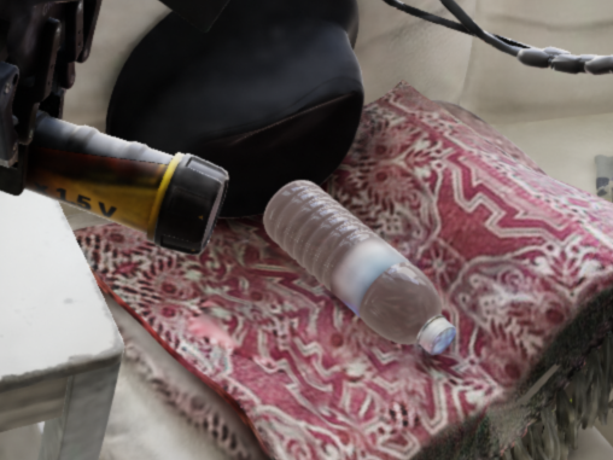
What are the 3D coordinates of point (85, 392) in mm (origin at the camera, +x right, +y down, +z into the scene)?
(-131, 97, 636)

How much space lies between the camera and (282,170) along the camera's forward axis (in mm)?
957

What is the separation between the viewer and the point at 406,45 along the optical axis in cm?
110.1

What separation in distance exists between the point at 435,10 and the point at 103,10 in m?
0.38

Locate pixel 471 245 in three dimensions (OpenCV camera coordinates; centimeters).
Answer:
(13.4, 1.3, 87.8)

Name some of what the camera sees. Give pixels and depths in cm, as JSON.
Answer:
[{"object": "clear plastic bottle", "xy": [387, 307], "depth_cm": 83.6}, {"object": "red patterned cloth", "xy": [402, 448], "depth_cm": 79.0}]

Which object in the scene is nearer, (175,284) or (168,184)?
(168,184)

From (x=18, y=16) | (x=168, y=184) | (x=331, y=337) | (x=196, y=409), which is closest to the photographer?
(x=18, y=16)

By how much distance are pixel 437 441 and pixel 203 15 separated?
461 millimetres

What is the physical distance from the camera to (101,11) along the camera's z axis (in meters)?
0.88

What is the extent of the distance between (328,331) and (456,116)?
0.28 metres

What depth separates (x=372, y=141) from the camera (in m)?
0.98

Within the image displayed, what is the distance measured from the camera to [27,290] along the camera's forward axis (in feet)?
2.09

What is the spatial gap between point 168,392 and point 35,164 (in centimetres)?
29.9

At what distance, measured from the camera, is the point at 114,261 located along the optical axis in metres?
0.89

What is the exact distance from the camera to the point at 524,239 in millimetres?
853

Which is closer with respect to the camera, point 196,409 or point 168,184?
point 168,184

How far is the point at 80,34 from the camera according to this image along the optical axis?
1.782 feet
